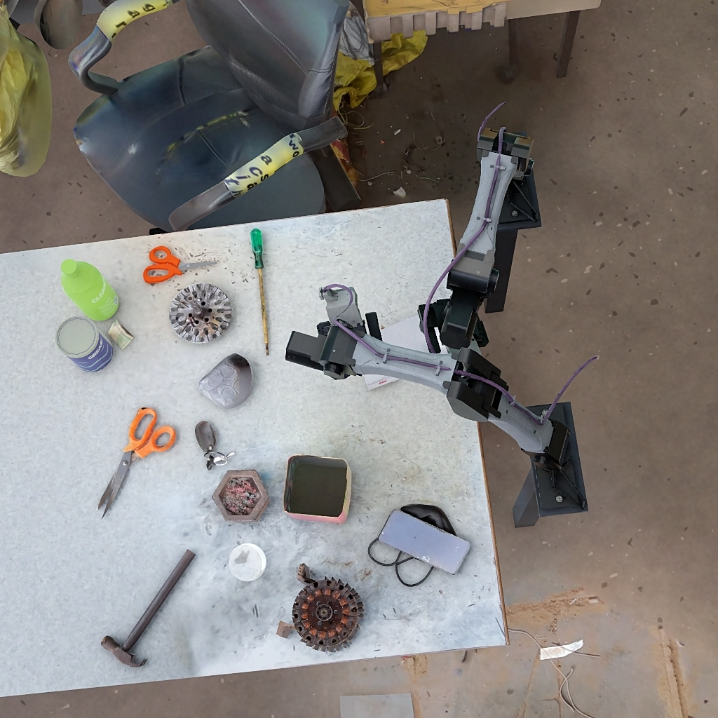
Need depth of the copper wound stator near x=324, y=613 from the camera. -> roughly 6.6 ft
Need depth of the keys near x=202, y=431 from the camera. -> roughly 7.4 ft
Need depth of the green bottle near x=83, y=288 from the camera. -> roughly 7.2 ft
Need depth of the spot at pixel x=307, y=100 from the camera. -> roughly 8.4 ft
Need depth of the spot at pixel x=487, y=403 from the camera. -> roughly 6.2 ft
